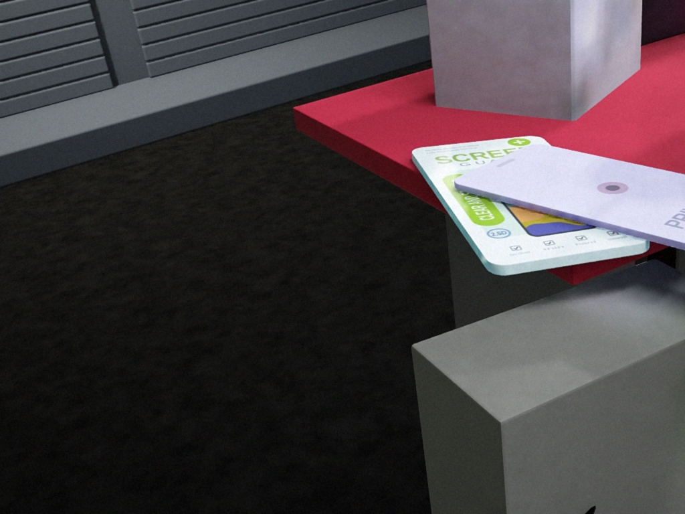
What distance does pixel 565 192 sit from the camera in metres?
0.408

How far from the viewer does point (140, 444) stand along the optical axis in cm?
200.8

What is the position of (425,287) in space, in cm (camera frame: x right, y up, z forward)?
(24.7, -9.0, 246.1)

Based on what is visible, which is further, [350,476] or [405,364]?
[405,364]

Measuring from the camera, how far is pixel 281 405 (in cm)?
206.4

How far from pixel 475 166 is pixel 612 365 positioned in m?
0.158

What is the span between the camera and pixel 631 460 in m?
0.366

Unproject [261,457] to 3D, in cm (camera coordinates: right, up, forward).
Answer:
(-18.7, -46.0, 190.5)

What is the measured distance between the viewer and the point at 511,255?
0.369m

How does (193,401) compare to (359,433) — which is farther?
(193,401)

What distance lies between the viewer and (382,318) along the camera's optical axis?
234.7 cm

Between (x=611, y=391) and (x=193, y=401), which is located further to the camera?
(x=193, y=401)

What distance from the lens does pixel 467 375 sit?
0.347 metres

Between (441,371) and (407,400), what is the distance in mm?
1689

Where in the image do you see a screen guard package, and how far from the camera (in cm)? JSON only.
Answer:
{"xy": [528, 236], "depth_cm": 38.3}

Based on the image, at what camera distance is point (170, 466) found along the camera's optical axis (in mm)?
1921

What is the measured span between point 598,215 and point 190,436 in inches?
69.06

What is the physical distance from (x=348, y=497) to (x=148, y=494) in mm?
453

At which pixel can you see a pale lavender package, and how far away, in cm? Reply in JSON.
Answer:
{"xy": [640, 204], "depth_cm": 38.7}
